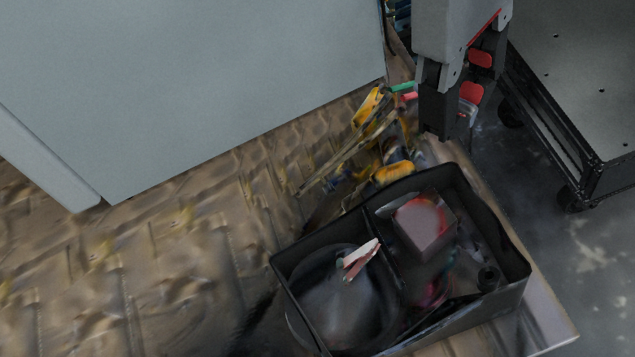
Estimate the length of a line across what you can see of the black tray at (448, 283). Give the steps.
Real size ≈ 33.6 cm
Opposite edges: (285, 314), (502, 226)
Apparent size = √((502 - 285)² + (314 - 226)²) = 234 px
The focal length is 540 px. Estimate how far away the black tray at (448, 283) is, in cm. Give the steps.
Depth = focal length · real size / apparent size = 540 · 33.6 / 234 = 77.5 cm
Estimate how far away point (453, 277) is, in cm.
79.0
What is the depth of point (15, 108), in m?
0.743
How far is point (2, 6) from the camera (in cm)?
63.3
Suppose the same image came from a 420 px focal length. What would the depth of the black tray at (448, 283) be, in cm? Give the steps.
Depth = focal length · real size / apparent size = 420 · 33.6 / 234 = 60.3 cm
